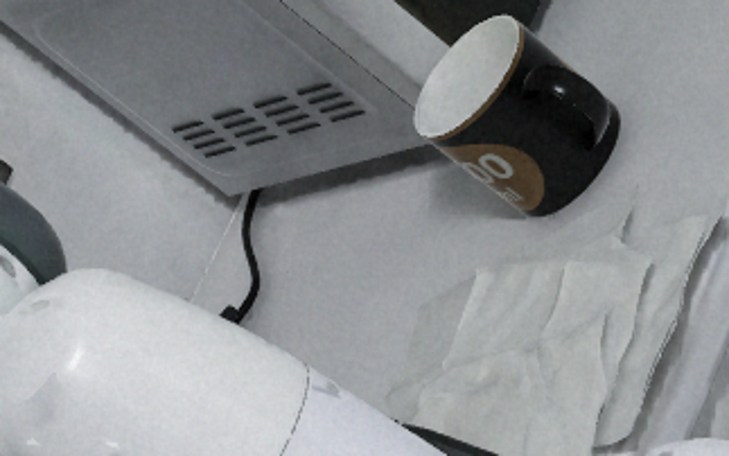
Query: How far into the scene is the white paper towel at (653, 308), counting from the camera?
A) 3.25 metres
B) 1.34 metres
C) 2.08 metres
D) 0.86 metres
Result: C) 2.08 metres
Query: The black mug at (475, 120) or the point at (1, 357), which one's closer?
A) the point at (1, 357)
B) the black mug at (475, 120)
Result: A) the point at (1, 357)
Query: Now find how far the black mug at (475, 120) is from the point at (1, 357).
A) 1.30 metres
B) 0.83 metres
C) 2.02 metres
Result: B) 0.83 metres
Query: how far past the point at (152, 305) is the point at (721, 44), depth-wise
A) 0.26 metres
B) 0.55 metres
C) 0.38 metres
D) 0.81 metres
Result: D) 0.81 metres
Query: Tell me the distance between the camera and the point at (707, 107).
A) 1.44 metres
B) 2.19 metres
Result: B) 2.19 metres
